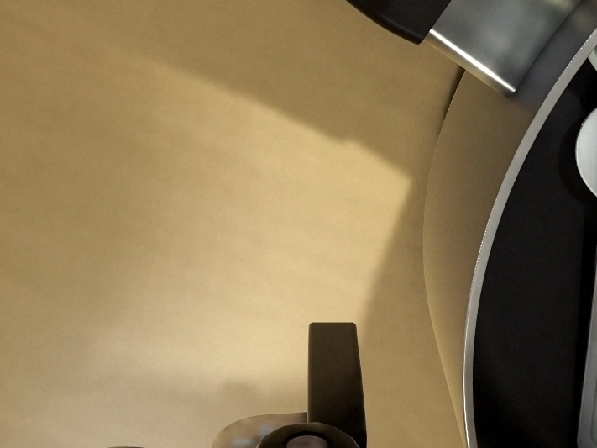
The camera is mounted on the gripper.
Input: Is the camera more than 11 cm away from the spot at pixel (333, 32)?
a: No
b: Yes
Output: b
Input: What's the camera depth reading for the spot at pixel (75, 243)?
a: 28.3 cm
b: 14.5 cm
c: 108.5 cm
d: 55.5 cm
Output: a
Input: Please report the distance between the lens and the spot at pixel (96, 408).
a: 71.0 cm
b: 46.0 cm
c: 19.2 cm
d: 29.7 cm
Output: d
